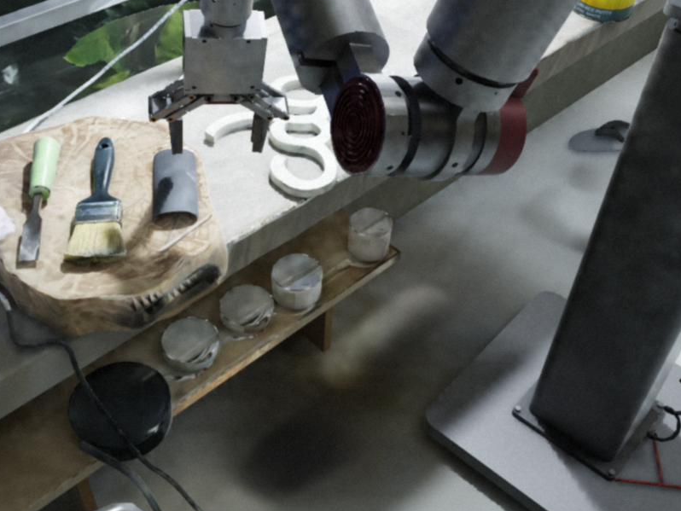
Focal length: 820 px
How far is the green handled chisel @ (44,182) from where the picture was taken? Tell me briefly.
I'd say 36.9 inches.
For this image, determine the depth of the cord @ (163,475). Tell me briefly.
39.5 inches.
So how far is the dark blue handled paintbrush @ (95,226) from the green handled chisel @ (44,182)? Tell me briefly.
That's roughly 3.7 inches.
need distance the cord @ (163,475) to the dark grey curved sheet @ (171,194)
Tell me briefly.
Best guess: 13.7 inches.
